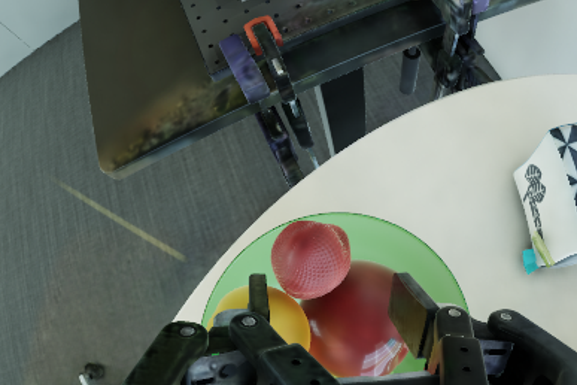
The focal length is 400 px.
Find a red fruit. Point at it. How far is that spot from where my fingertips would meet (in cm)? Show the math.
Where the fingertips would meet: at (328, 293), depth ≈ 17.0 cm
Red fruit: at (304, 266), depth ≈ 19.5 cm
Forward = object depth - fingertip depth = 19.5 - 17.0 = 2.5 cm
Right of the fingertips ≈ -0.7 cm
Down from the fingertips ≈ -0.9 cm
Straight-line distance = √(forward² + right² + down²) = √(2.5² + (-0.7)² + (-0.9)²) = 2.7 cm
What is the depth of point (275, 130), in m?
0.380
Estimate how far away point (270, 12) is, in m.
0.385
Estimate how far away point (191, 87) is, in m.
0.402
